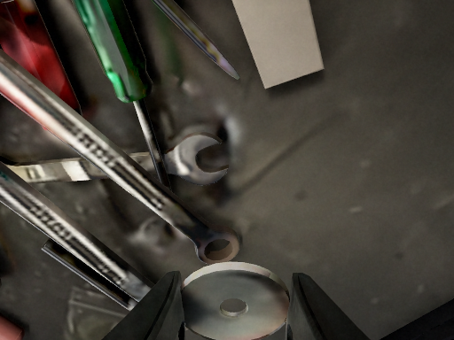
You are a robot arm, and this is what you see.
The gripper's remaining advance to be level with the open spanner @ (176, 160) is 4 in.
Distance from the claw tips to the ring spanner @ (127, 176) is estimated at 3 in.
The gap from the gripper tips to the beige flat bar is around 4 in.
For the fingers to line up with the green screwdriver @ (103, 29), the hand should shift 2 in to the left.
